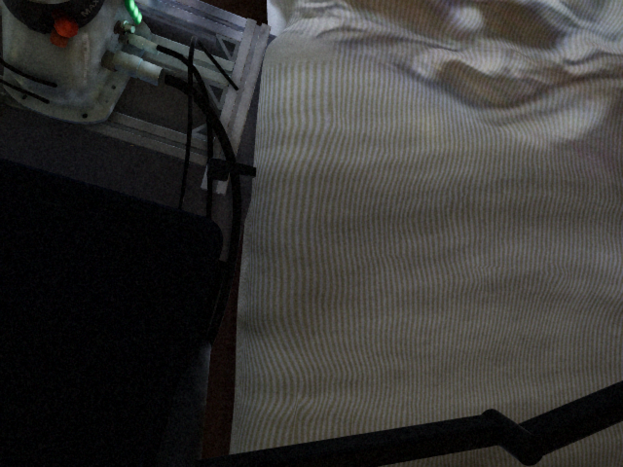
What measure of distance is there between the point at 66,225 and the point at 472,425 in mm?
471

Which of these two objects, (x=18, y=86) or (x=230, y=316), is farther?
(x=230, y=316)

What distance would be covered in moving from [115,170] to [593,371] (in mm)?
838

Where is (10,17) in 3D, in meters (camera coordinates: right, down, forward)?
(-0.355, -0.254, 0.510)

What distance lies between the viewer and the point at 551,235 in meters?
0.69

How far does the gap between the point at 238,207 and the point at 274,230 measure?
0.09 meters

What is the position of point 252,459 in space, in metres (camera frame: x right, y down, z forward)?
(-0.045, 0.173, 0.331)

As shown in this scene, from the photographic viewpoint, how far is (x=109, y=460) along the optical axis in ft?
1.68

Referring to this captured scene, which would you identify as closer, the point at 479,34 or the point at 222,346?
the point at 479,34

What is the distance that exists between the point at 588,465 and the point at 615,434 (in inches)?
2.84

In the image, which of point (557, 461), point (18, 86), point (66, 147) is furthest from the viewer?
point (557, 461)

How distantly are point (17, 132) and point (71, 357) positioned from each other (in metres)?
0.36

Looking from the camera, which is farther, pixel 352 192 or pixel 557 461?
pixel 557 461

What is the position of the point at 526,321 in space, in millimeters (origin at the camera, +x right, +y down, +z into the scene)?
(342, 140, 691)

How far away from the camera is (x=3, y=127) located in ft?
2.09

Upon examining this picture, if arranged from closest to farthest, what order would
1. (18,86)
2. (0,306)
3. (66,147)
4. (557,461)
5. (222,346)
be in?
(0,306)
(18,86)
(66,147)
(557,461)
(222,346)

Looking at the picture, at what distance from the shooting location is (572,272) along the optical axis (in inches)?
27.96

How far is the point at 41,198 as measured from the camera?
49.3 cm

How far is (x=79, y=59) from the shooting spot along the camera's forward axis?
541 millimetres

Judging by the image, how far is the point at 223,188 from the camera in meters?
0.66

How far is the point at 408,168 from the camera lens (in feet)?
2.06

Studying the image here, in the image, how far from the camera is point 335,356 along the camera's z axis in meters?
0.62

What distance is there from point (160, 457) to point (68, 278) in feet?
0.85
